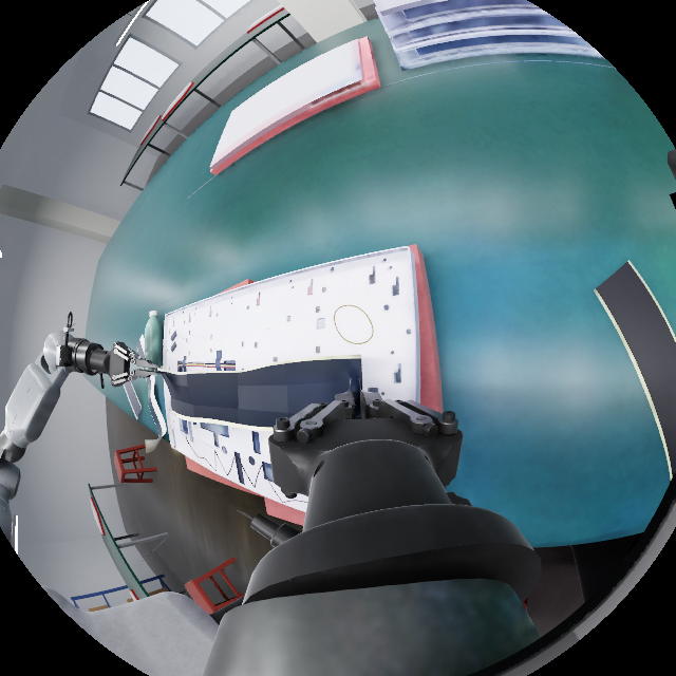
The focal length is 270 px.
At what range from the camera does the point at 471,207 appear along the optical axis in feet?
1.015

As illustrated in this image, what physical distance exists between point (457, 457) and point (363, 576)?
0.099 metres

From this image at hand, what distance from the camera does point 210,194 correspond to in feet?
2.300

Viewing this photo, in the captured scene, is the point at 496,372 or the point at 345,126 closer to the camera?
the point at 496,372

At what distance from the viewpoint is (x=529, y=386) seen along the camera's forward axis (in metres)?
0.254

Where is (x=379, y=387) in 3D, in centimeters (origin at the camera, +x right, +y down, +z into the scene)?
(4.4, 5.2, 27.7)

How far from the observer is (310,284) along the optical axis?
330mm

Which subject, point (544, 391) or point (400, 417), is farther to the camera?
point (544, 391)

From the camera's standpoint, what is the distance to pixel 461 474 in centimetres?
28.0

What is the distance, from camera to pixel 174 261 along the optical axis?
2.493 ft

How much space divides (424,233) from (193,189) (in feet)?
2.974

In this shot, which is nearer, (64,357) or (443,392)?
(443,392)

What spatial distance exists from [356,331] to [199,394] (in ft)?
0.963

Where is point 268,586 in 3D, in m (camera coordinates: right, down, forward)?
(-0.011, 0.041, 0.030)

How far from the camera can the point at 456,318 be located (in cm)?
31.0

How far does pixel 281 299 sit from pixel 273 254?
0.614ft

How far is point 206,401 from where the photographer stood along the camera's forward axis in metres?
0.394

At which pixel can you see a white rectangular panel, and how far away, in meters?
(260, 117), 0.571 meters
